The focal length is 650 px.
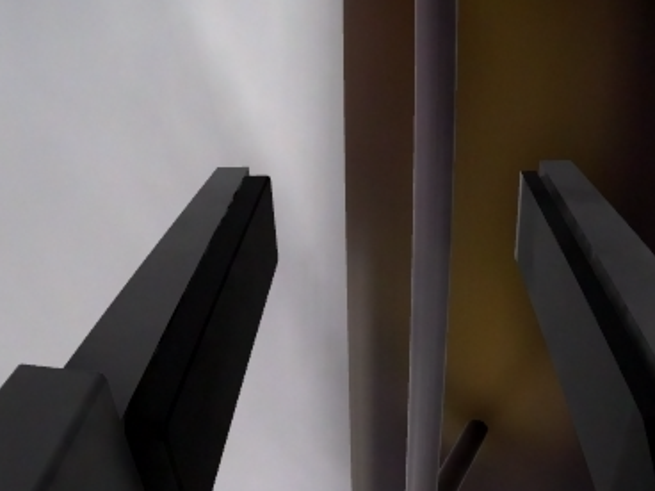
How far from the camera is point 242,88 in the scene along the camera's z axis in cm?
14.8

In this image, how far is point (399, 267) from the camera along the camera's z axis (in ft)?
0.385

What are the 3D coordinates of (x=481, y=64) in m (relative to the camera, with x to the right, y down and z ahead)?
(0.024, -0.028, 0.097)

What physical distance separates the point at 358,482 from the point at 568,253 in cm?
10.1

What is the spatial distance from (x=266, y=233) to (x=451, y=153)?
2.4 cm

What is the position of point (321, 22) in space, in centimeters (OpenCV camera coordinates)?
(-0.2, -4.7, 13.1)

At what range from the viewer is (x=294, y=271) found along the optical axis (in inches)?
6.26

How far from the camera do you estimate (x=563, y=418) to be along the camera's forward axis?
0.113 metres

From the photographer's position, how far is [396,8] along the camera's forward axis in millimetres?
100

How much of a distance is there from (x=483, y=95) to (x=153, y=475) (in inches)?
3.06

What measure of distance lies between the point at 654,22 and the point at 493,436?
0.081 metres

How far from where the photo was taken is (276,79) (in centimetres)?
14.2

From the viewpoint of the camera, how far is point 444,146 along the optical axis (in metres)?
0.070

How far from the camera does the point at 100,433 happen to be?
3.8cm

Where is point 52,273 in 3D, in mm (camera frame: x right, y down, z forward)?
(-93, 11, 208)

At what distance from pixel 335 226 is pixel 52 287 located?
4.57 inches

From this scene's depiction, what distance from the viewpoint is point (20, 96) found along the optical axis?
0.613ft
